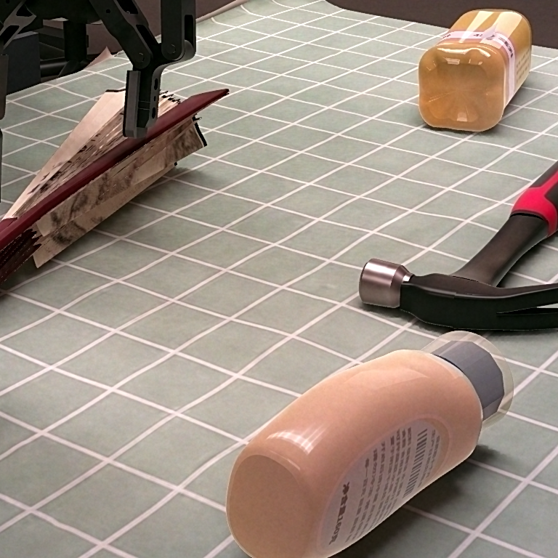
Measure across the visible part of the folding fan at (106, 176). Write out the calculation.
True size ≈ 5.5 cm
Opposite edges: (73, 130), (126, 203)
Size in pixels = √((126 - 73)² + (203 - 130)²) = 90 px
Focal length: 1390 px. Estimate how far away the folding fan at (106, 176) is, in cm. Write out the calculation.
Depth = focal length × true size / size in pixels = 1390 × 5.5 / 90 = 84.9 cm
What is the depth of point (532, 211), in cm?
80.8
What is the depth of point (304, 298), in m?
0.74
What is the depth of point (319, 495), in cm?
48.7
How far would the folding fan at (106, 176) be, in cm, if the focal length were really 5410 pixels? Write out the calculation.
Depth = focal length × true size / size in pixels = 5410 × 5.5 / 90 = 330.6 cm
